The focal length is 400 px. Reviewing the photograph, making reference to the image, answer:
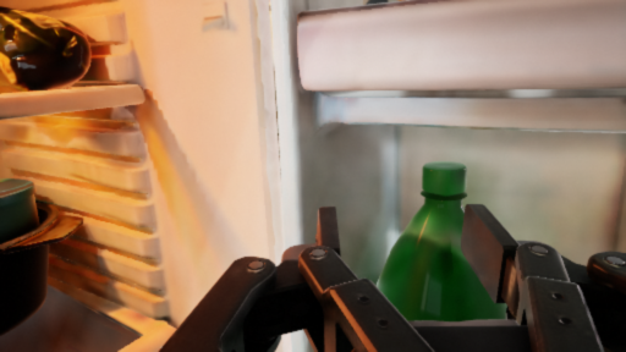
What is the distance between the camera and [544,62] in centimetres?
17.3

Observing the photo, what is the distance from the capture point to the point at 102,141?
50.6 centimetres

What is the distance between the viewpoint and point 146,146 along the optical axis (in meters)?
0.484

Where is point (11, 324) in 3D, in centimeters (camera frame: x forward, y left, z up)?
(52.8, 39.3, -19.4)

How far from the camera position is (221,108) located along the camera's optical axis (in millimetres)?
412

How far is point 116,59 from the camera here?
1.509ft

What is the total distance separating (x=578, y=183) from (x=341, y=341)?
10.83 inches

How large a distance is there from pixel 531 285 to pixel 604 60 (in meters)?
0.118

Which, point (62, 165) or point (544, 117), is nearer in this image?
point (544, 117)

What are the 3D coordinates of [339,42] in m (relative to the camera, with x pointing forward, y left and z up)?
(0.215, -0.014, 0.071)

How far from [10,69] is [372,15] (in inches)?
16.10

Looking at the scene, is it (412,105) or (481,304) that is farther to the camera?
(481,304)

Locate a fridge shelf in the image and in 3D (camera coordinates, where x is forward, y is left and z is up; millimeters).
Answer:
(109,95), at (420, 211, 83)

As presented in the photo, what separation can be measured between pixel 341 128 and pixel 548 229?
0.182m

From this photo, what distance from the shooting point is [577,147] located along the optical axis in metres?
0.291

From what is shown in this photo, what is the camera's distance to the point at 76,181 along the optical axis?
1.901 ft

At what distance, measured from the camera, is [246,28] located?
0.375 metres

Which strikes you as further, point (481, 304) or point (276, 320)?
point (481, 304)
